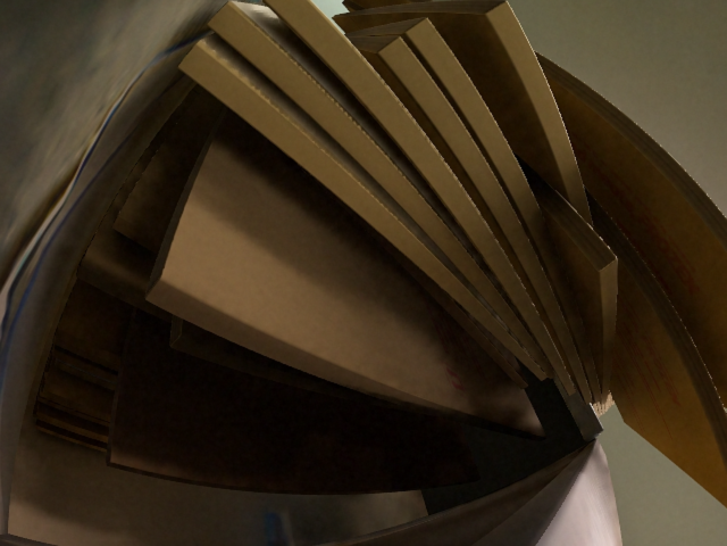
> Determine the distance from the flat carton at [432, 172] to point [89, 251]. In inches, please. Answer in JSON.
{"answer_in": 5.3}
> From where this photo was taken, how far away is point [89, 251] (inches)? Answer in JSON.
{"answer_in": 4.2}
> The flat carton at [432, 172] is how far from the camera (inches)? Answer in JSON.
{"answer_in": 4.2}
> Is the separation between point [552, 150] and the camera under 5 inches? Answer in JSON.
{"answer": true}
